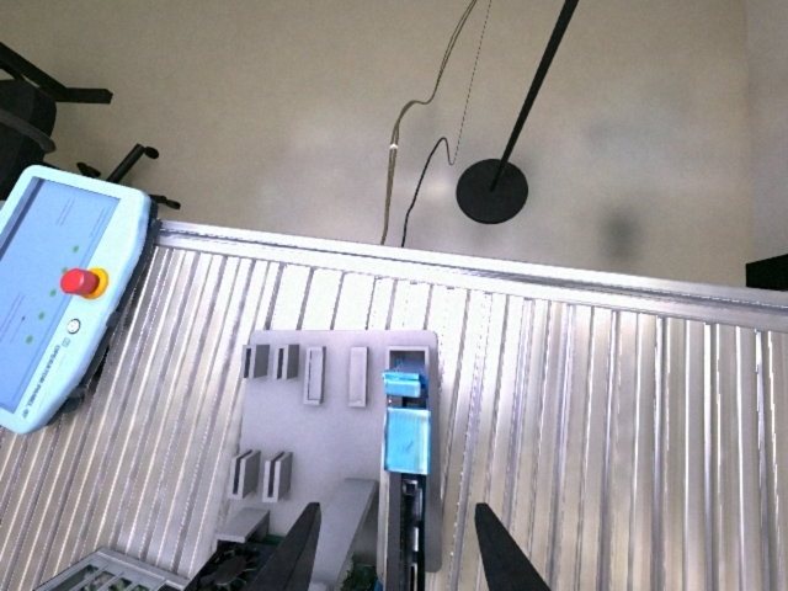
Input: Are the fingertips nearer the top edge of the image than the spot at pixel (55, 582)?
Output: Yes.
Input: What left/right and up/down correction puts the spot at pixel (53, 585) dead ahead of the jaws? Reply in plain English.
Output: To aim the arm at the spot at pixel (53, 585), jog it 12.4 inches to the left and 8.3 inches down.
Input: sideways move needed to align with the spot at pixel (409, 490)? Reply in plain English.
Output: The side-to-side move that centers the gripper on the spot at pixel (409, 490) is 0.2 inches to the right.
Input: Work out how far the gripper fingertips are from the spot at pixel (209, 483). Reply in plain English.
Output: Distance from the fingertips to the spot at pixel (209, 483): 11.5 inches.
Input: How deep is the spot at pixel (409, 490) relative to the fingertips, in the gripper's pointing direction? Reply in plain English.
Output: Looking down the gripper's axis, the fingertips are behind the spot at pixel (409, 490) by 0.5 inches.
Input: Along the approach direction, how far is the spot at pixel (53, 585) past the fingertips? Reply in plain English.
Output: The spot at pixel (53, 585) lies ahead of the gripper tips, along the gripper axis, by 3.2 inches.
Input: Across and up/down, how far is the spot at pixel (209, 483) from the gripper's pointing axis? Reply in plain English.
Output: To line the gripper up with the spot at pixel (209, 483) in its own frame, it should move 7.9 inches to the left and 6.3 inches down.
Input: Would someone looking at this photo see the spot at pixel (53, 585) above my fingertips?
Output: No.
